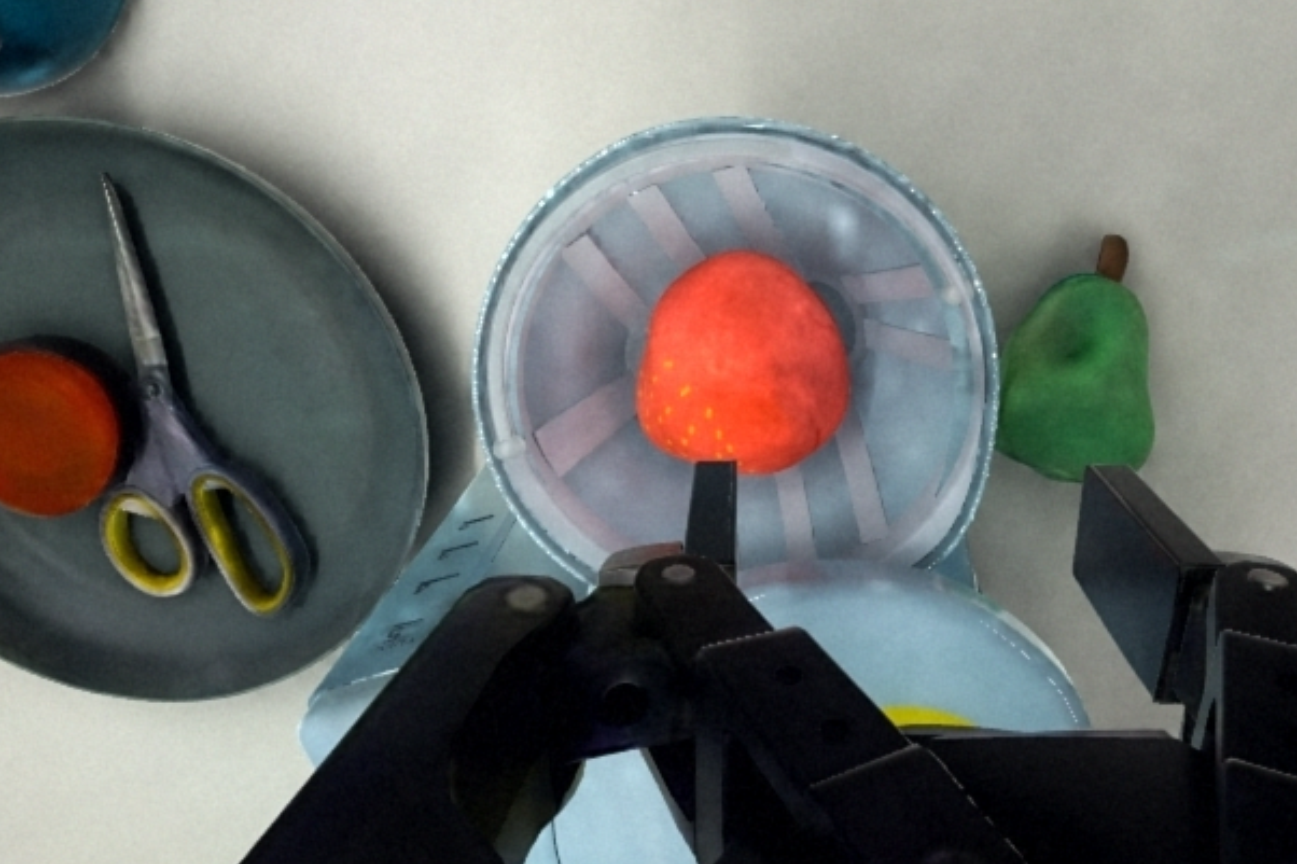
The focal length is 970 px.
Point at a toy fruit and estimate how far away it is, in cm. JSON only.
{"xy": [757, 347], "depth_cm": 20.6}
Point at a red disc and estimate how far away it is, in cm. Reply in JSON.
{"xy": [20, 457], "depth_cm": 40.1}
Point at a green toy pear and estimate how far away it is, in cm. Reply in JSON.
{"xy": [1043, 423], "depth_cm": 34.8}
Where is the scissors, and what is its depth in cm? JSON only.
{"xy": [154, 416], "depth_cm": 40.8}
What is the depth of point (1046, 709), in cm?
21.8
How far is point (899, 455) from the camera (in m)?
0.235
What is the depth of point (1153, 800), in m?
0.088
